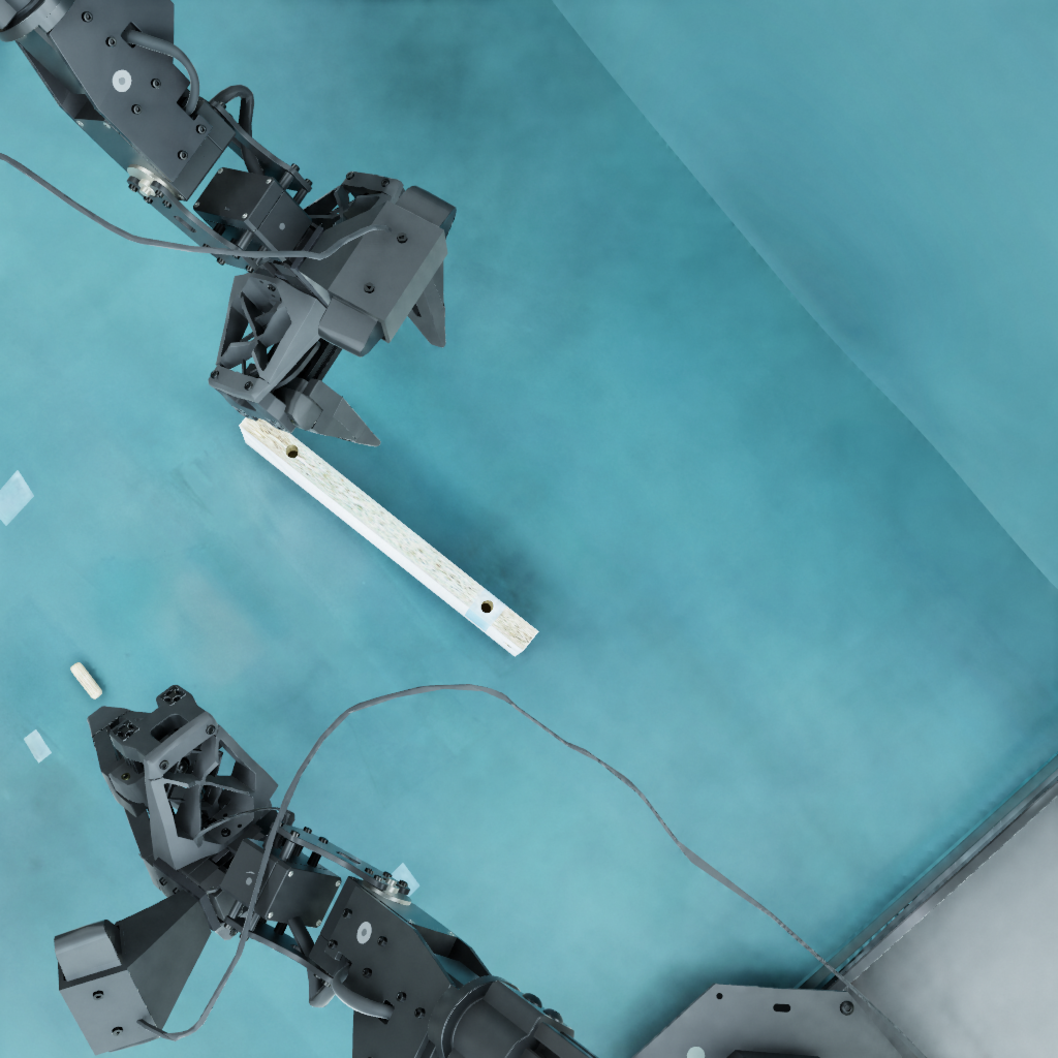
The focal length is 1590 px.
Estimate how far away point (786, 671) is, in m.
1.033
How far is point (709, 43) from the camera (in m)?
0.985
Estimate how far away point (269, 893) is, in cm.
77.9
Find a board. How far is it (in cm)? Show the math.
Pixel: (395, 548)
Opposite edges: (244, 419), (527, 644)
Apparent span = √((527 − 244)² + (644 − 419)²) = 362 px
Actual span ≈ 22.0 cm
Depth = focal length × actual span / apparent span = 1590 × 22.0 / 362 = 96.6 cm
